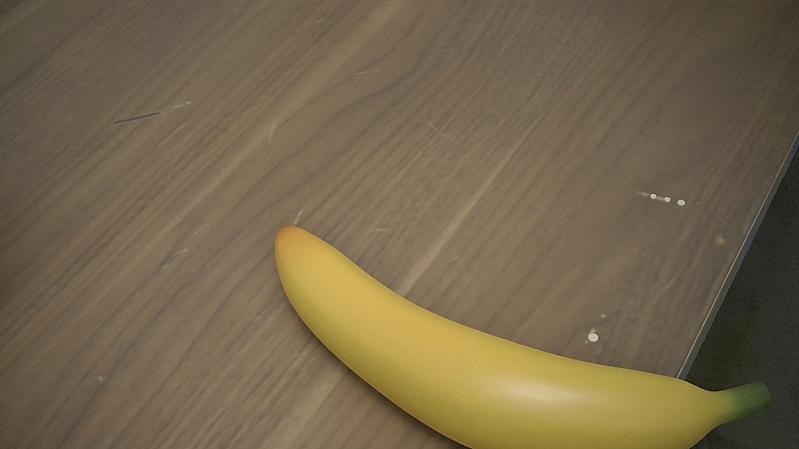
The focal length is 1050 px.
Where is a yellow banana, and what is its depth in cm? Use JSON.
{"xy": [613, 405], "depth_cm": 33.8}
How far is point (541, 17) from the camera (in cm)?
55.8
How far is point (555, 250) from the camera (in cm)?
43.8
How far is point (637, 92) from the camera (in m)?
0.511
